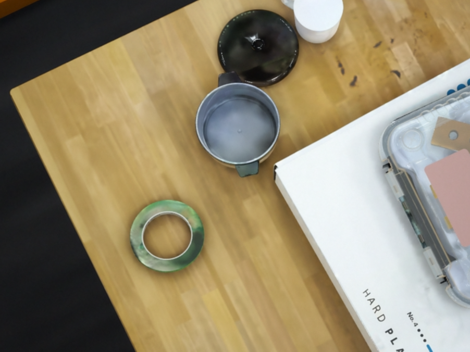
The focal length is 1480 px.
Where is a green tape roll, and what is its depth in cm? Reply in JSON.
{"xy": [188, 255], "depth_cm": 216.6}
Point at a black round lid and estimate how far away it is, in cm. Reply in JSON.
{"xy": [257, 44], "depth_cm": 222.6}
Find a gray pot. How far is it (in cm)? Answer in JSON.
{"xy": [230, 123], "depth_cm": 222.7}
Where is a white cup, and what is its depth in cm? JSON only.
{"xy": [325, 4], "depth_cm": 217.9}
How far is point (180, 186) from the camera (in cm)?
221.0
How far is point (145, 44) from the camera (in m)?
2.254
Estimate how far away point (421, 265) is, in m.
2.074
